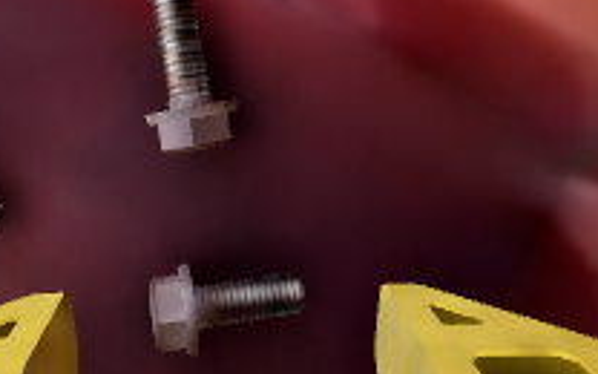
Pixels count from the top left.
Q: Checking: how far is the loose bolt at (194, 306) from point (133, 1)?
(A) 0.04 metres
(B) 0.02 metres
(C) 0.03 metres
(D) 0.07 metres
A: A
Q: Estimate how far from the lens the loose bolt at (194, 306) is.
(A) 0.21 metres
(B) 0.14 metres
(C) 0.09 metres
(D) 0.31 metres
A: C
Q: How far apart are point (245, 7) and point (231, 87) in real space, point to point in m? No need to be exact.
A: 0.01 metres
Q: From point (553, 139), how far is point (323, 274)?
(A) 0.02 metres
(B) 0.04 metres
A: B
Q: Depth estimate for point (133, 1), please.
(A) 0.02 metres
(B) 0.05 metres
(C) 0.03 metres
(D) 0.09 metres
A: D
